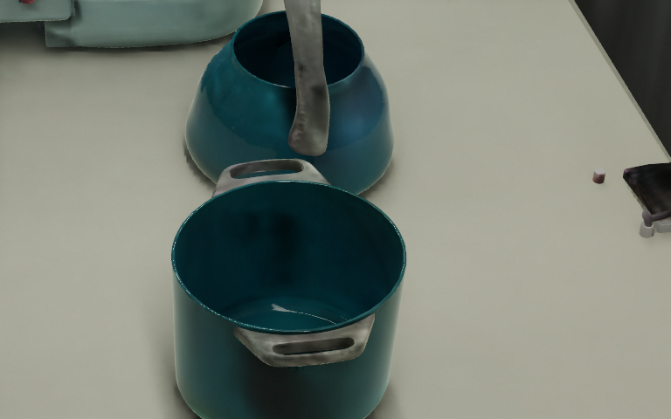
the teal pot at (305, 276) depth estimate (millimeters) ... 864
lens-to-pixel (269, 386) distance (millimeters) ... 767
d(the teal pot at (305, 276), pixel (144, 312)) (millimeters) ... 88
3D dist pixel (364, 16) to pixel (601, 122) (millimeters) ... 185
lens-to-pixel (364, 16) distance (millimeters) ... 1107
